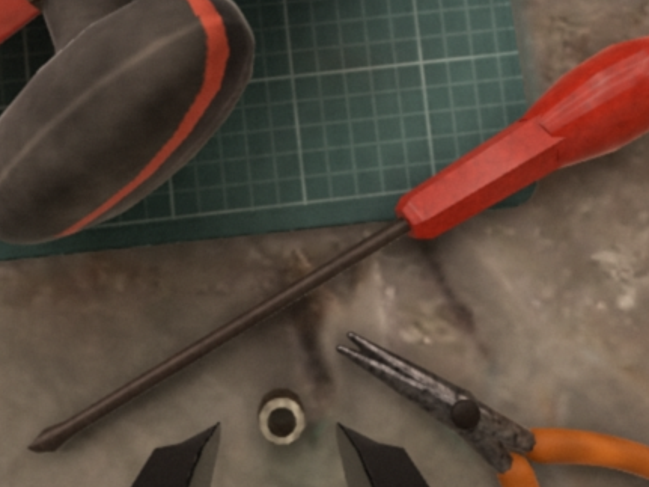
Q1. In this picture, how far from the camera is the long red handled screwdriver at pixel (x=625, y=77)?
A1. 15.6 cm or so.

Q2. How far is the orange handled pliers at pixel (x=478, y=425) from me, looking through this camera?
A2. Around 15.8 cm.

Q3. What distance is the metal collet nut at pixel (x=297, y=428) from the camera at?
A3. I'd say 15.1 cm.

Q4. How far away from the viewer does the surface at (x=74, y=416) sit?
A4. Estimated at 14.6 cm.

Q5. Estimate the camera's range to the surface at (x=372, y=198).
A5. Close to 17.3 cm.

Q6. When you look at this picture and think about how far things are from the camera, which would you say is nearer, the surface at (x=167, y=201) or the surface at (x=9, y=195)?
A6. The surface at (x=9, y=195) is nearer.

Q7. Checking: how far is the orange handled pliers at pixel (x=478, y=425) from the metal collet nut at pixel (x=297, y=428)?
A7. It's about 6.6 cm.

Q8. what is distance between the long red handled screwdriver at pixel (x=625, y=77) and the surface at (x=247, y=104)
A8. 13.2 cm or so.

